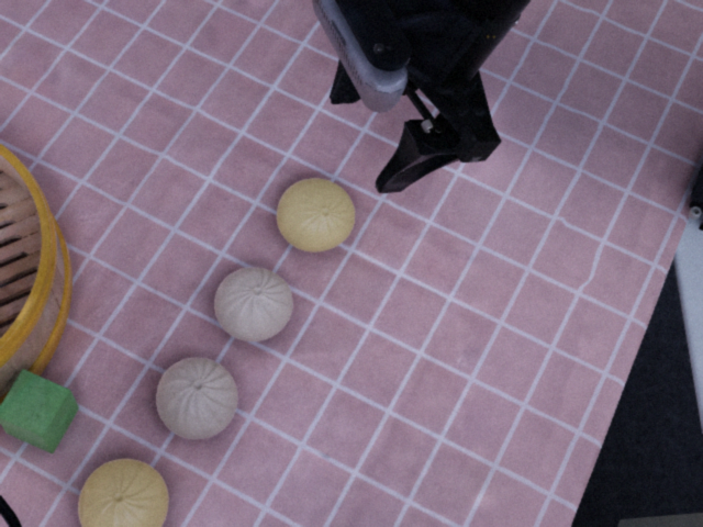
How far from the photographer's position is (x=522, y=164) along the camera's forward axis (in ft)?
2.675

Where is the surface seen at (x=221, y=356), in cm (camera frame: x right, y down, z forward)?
(-8.8, 6.3, 73.8)

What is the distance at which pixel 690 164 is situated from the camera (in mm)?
821

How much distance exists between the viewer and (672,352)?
1.568 m

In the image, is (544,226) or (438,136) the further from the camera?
(544,226)

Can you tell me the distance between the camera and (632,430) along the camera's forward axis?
4.963 feet

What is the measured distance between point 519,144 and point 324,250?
0.172 meters

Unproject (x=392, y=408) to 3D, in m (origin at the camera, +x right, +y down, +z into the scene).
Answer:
(0.027, 0.096, 0.725)

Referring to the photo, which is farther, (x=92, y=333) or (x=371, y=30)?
(x=92, y=333)

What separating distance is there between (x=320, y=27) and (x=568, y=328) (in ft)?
1.016

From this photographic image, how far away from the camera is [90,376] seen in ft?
2.384

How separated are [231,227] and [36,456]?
0.673ft

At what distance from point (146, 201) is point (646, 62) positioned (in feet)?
1.325

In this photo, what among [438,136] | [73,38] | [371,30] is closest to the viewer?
[371,30]

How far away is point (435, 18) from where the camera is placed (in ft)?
1.917

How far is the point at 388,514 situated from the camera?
69.3cm

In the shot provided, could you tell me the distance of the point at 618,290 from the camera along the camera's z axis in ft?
2.529
